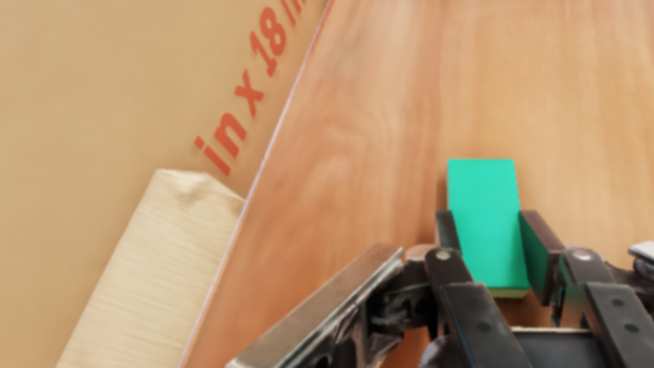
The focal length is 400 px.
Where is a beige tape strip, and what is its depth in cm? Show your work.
Location: (149, 321)
Edge pixels: (93, 290), (188, 337)
Size in the image = √((188 - 93)² + (337 - 290)²) = 106 px
Physical size ≈ 4.0 cm
Depth = focal length · physical size / size in the image = 400 · 4.0 / 106 = 15.1 cm
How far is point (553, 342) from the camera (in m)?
0.089
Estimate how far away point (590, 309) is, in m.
0.091
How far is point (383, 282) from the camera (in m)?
0.110
